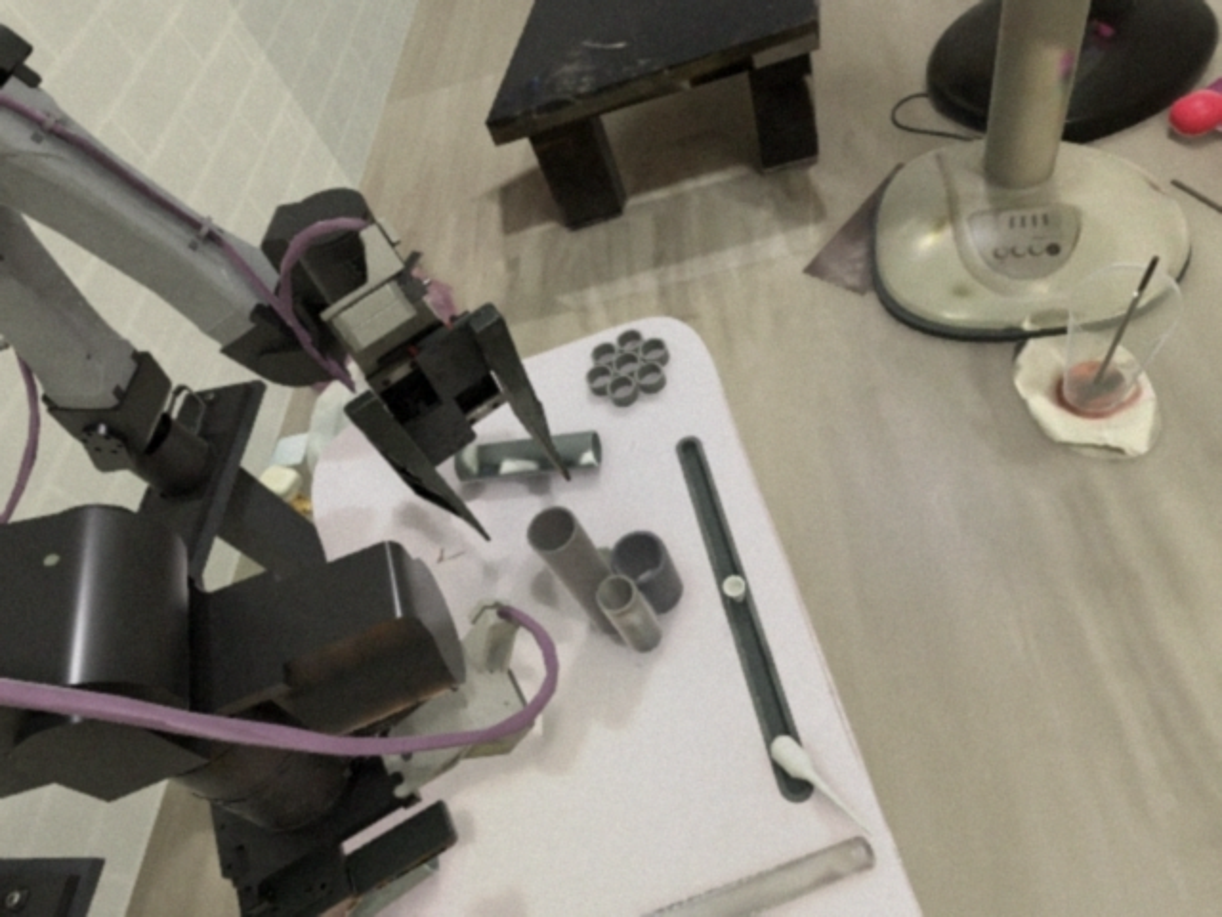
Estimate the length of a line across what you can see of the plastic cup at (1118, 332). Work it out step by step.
Actual span ≈ 9.7 cm
Edge pixels: (1069, 296), (1152, 358)
Apparent span = √((1152 - 1069)² + (358 - 296)²) = 104 px
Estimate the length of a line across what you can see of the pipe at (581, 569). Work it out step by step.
Actual span ≈ 3.2 cm
Edge pixels: (561, 585), (601, 555)
Apparent span = √((601 - 561)² + (585 - 555)²) = 50 px
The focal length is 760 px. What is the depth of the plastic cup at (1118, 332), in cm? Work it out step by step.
Depth = focal length · actual span / apparent span = 760 · 9.7 / 104 = 70.9 cm
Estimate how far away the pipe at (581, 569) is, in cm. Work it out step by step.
Depth = focal length · actual span / apparent span = 760 · 3.2 / 50 = 48.6 cm
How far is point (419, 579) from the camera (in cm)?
31.1
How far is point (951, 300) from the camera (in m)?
0.91
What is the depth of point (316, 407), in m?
1.15
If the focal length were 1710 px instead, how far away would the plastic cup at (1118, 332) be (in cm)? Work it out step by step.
Depth = focal length · actual span / apparent span = 1710 · 9.7 / 104 = 159.5 cm
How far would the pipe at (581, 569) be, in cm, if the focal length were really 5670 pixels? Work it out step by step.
Depth = focal length · actual span / apparent span = 5670 · 3.2 / 50 = 362.9 cm
